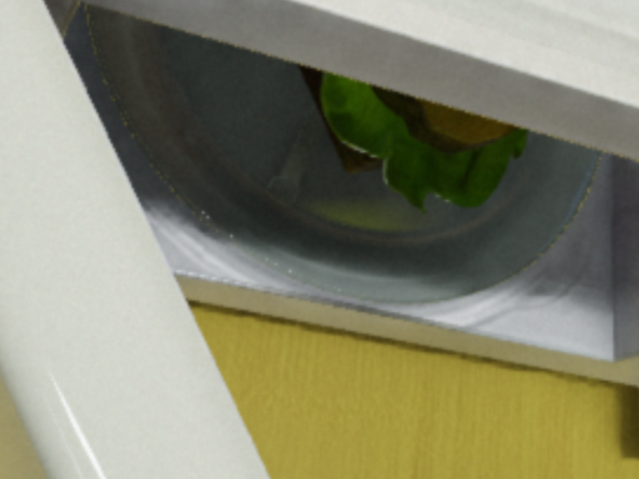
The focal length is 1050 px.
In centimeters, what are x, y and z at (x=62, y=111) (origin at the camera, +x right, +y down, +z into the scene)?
(-4.2, -2.1, 17.2)

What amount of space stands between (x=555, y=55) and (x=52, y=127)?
106 millimetres

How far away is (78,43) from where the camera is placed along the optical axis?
1.316 ft

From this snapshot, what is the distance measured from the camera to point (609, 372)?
0.484 meters

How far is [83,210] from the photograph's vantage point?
170mm

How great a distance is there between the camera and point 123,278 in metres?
0.169

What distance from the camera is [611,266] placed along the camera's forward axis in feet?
1.571

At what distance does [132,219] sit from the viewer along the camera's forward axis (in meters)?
0.173

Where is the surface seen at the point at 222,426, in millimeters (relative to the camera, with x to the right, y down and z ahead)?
(-16, 30, 170)

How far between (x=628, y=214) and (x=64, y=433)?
366 mm

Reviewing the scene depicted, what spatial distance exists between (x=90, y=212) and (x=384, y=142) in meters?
0.240

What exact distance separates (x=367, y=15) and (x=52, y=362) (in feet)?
0.293

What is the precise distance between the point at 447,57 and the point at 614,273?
28.1 cm

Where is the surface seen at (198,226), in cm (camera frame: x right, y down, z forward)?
(-4.6, -0.5, 40.1)

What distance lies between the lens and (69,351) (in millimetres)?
163

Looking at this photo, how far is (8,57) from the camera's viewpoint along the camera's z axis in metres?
0.171

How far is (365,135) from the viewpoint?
409 mm
